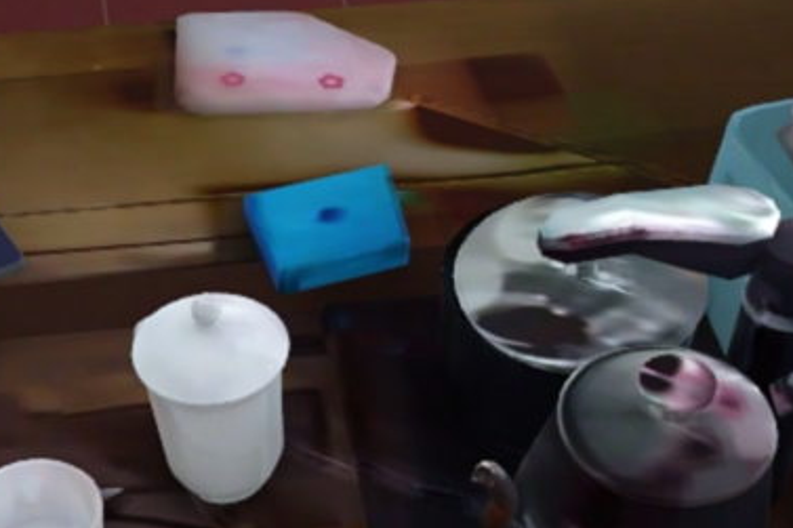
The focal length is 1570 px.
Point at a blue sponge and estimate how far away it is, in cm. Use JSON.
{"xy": [369, 213], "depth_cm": 105.8}
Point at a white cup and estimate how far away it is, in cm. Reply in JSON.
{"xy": [53, 503], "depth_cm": 94.8}
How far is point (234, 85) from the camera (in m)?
1.173
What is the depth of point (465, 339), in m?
0.943
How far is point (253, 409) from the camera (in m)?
0.910
